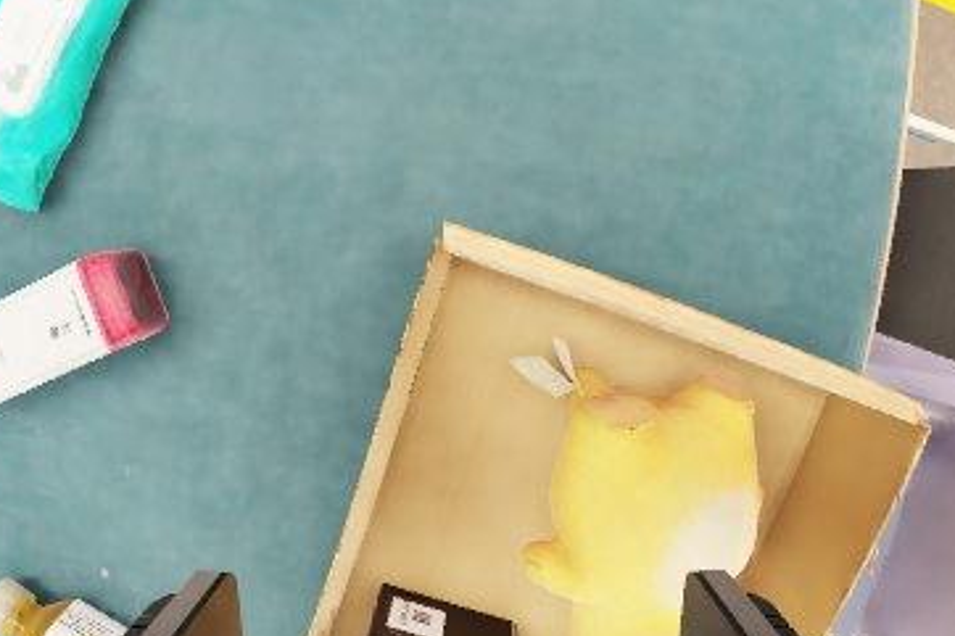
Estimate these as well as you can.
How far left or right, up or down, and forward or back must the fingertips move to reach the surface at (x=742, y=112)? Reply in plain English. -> The hand-frame displacement from the fingertips to the surface at (x=742, y=112) is 6.4 in right, 6.4 in up and 11.7 in forward.
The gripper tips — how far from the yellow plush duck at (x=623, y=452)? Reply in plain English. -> Straight-line range from the fingertips to the yellow plush duck: 8.3 in.
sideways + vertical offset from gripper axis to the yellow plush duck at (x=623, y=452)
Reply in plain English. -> The alignment correction needed for the yellow plush duck at (x=623, y=452) in gripper coordinates is 2.9 in right and 0.6 in down.
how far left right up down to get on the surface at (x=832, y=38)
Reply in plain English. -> The planar move that aligns the end effector with the surface at (x=832, y=38) is 8.8 in right and 8.4 in up.
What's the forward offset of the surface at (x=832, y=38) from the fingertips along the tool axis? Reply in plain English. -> The gripper's remaining advance to be level with the surface at (x=832, y=38) is 11.5 in.
